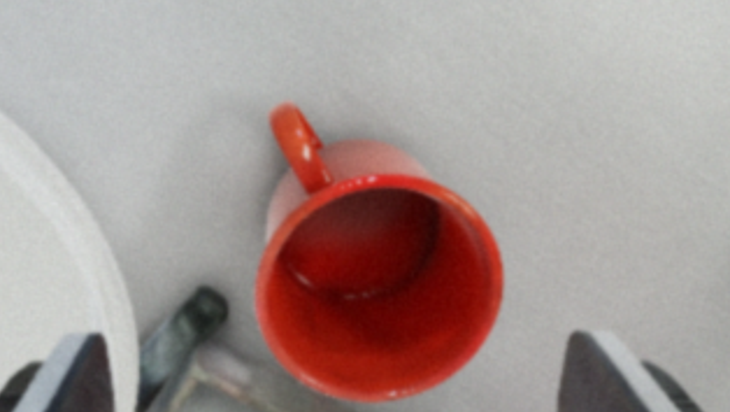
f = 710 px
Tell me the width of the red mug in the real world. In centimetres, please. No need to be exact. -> approx. 8 cm
